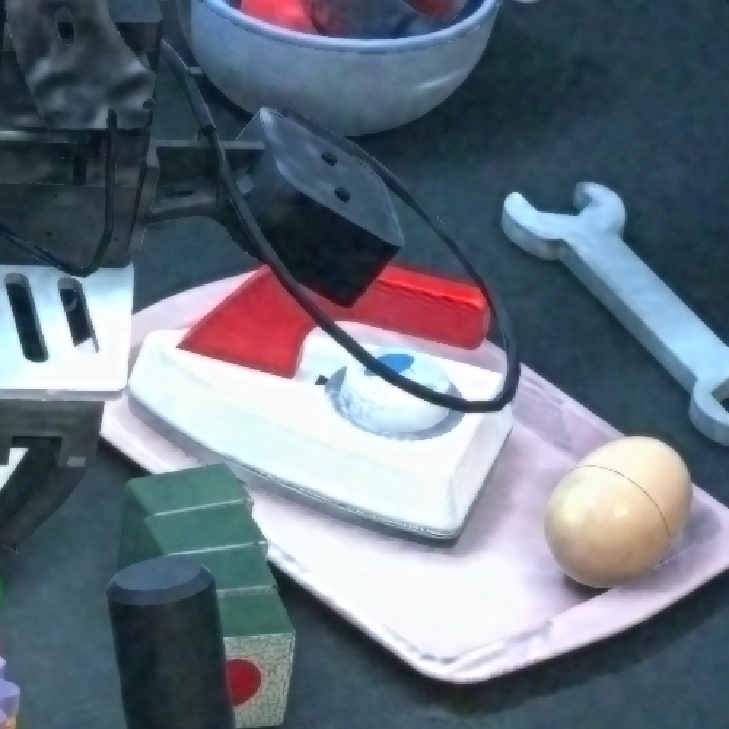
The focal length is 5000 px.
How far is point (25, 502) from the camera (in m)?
1.450
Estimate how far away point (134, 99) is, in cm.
138.2
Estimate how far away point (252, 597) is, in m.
1.567
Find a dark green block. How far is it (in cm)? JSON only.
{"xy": [139, 490], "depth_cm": 160.9}
